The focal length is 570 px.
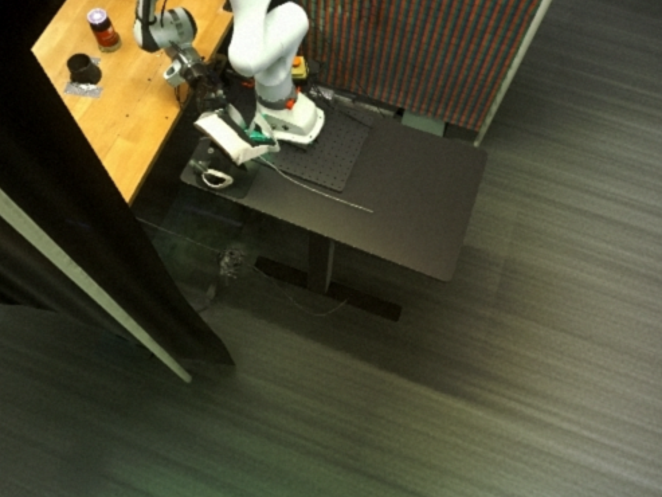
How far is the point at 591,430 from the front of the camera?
2370 millimetres

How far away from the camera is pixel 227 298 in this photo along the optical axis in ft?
8.292

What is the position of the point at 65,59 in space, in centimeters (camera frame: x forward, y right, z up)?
(194.7, -92.1, 65.3)

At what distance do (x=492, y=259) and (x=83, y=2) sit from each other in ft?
6.539

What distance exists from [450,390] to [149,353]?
1.291m

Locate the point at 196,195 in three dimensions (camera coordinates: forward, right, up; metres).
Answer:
(2.725, -0.648, 0.256)

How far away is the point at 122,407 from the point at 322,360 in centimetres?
85.3

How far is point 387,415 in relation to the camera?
7.738 feet

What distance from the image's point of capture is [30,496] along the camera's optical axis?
2180mm

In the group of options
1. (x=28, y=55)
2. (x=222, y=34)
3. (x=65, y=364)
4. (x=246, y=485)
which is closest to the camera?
(x=28, y=55)

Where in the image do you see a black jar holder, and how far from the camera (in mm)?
(86, 78), 1882 mm

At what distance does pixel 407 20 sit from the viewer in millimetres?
2330

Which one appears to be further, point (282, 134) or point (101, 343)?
point (101, 343)

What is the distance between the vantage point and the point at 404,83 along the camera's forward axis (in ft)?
8.670

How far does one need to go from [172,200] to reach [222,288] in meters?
0.515

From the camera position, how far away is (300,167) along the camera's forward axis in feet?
5.963

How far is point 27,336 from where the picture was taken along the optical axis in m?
2.424

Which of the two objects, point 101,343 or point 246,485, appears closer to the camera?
point 246,485
